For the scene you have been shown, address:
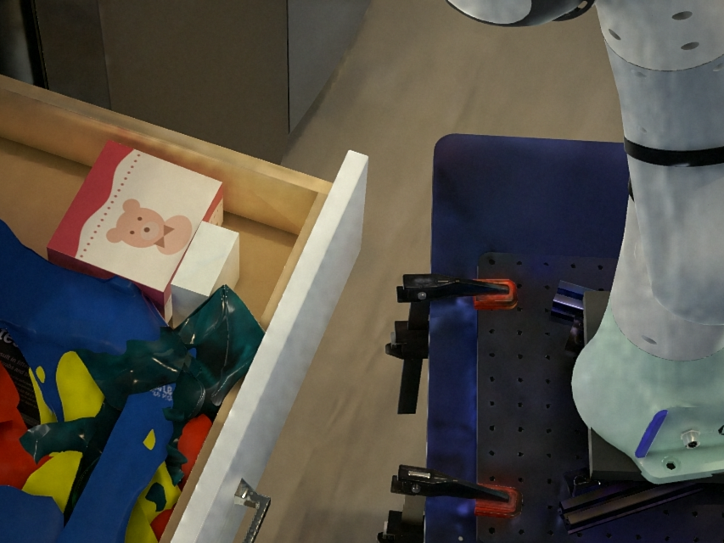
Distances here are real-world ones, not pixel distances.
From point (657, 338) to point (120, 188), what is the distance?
543mm

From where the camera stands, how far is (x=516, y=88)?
3.20 meters

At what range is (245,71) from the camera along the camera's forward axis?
2.63 meters

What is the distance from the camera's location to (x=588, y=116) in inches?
124.95

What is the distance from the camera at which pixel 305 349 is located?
2098 millimetres

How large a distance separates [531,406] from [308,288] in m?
0.23

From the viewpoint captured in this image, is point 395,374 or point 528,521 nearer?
point 528,521

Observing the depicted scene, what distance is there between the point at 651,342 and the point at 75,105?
610 millimetres

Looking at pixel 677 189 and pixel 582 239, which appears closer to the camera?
pixel 677 189

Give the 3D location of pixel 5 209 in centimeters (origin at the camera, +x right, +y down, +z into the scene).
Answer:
(-33.8, -5.9, 217.5)

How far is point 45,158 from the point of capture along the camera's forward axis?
86.95 inches

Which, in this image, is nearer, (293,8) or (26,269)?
(26,269)

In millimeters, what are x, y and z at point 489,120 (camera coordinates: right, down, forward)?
(176, -209, 3165)

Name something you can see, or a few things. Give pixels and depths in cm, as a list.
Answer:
- blue plastic material (87, 316): 203.0 cm

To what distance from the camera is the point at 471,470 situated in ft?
6.66

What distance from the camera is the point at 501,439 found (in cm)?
203.4

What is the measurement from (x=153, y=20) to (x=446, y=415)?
51.1 centimetres

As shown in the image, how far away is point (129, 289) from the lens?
2064 mm
